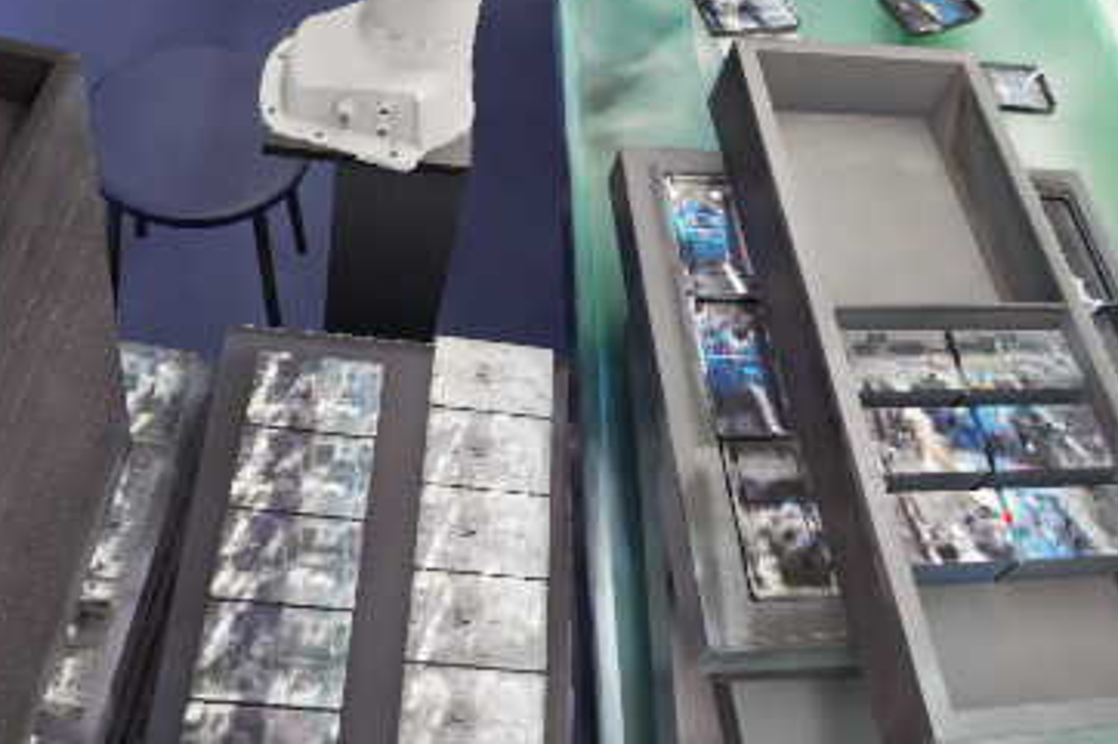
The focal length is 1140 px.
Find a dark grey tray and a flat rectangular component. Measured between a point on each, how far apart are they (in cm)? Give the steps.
Dark grey tray: pixel (372, 625), depth ≈ 85.9 cm
Flat rectangular component: pixel (745, 344), depth ≈ 86.2 cm
Gap across the image ≈ 35.3 cm
Depth gap = 86.2 − 85.9 = 0.3 cm
Distance = √(gap across the image² + depth gap²) = √(35.3² + 0.3²) = 35.3 cm
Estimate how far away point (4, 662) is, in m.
0.744
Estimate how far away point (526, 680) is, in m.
0.854
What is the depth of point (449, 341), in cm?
101.6
